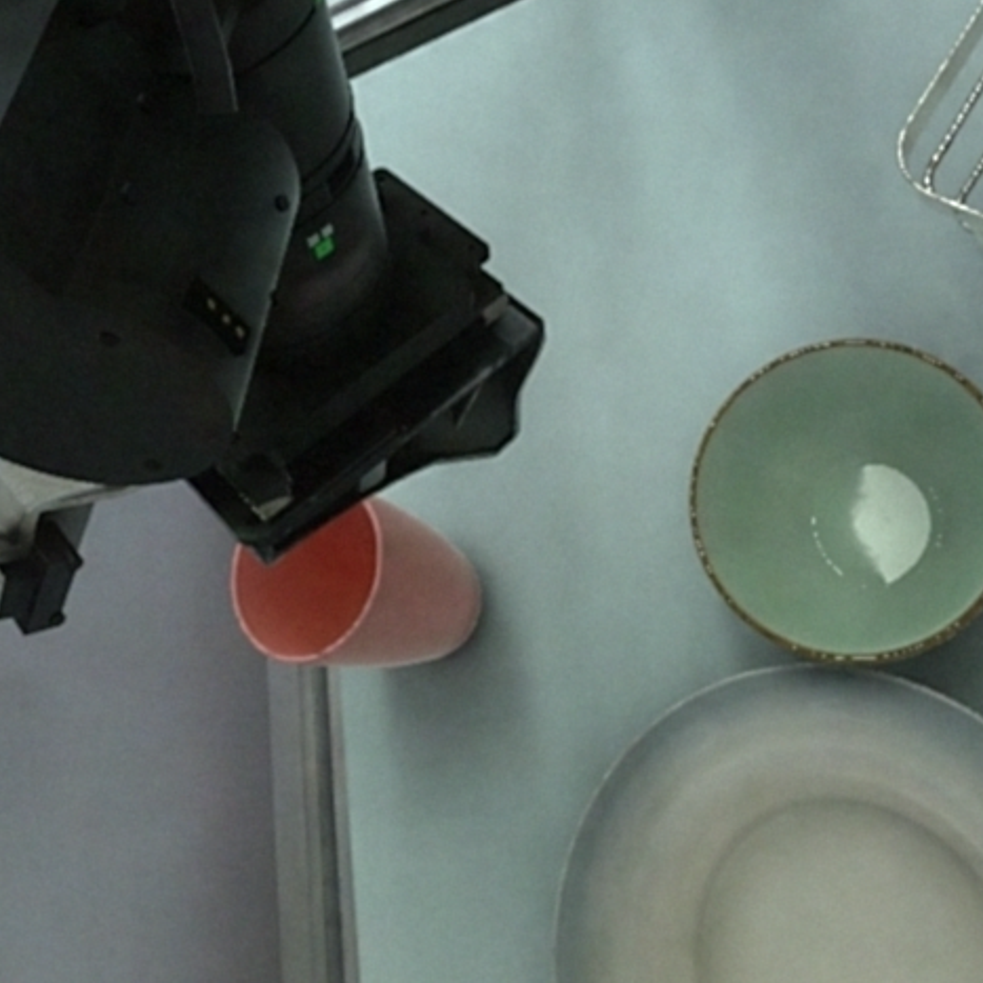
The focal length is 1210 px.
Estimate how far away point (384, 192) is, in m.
0.34
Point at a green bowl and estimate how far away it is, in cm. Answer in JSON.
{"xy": [920, 478], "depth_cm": 48.6}
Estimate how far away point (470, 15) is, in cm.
73.2
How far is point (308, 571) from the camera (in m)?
0.56
